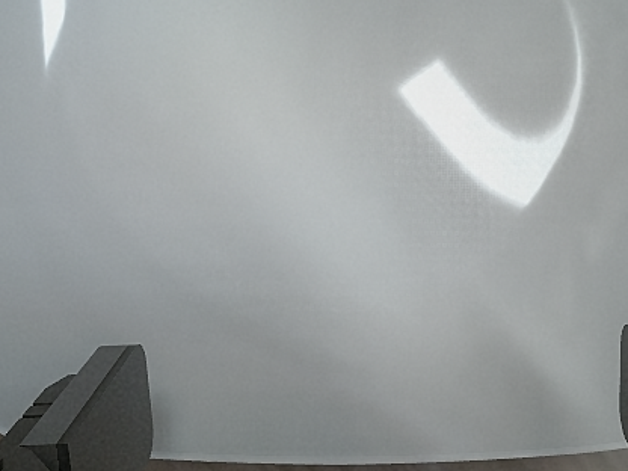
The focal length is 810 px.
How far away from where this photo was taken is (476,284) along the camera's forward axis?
211 millimetres

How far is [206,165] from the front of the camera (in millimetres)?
220

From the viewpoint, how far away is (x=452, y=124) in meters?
0.217

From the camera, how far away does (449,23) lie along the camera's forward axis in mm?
219

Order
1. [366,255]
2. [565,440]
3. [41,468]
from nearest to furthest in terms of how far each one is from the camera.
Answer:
1. [41,468]
2. [565,440]
3. [366,255]

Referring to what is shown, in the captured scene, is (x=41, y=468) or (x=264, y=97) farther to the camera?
(x=264, y=97)

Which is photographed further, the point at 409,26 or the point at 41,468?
the point at 409,26

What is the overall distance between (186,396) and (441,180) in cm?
8.6

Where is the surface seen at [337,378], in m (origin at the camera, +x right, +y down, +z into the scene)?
(0.006, 0.036, 0.208)

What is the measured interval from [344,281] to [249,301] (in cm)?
2.5

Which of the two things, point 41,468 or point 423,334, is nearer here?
point 41,468

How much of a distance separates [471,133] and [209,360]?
0.299 feet

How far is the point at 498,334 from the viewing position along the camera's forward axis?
8.13 inches

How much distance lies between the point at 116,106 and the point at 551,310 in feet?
0.418

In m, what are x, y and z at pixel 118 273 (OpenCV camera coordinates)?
(-0.050, 0.010, 0.213)

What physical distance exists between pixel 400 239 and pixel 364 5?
66 mm

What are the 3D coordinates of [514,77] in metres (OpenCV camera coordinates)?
(0.055, -0.043, 0.216)

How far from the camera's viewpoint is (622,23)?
0.213 m

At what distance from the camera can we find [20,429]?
0.412ft

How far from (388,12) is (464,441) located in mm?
115

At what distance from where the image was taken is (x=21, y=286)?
20.8 centimetres

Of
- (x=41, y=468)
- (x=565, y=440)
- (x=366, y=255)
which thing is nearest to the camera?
(x=41, y=468)

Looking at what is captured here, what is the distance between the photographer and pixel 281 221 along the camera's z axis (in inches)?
8.56
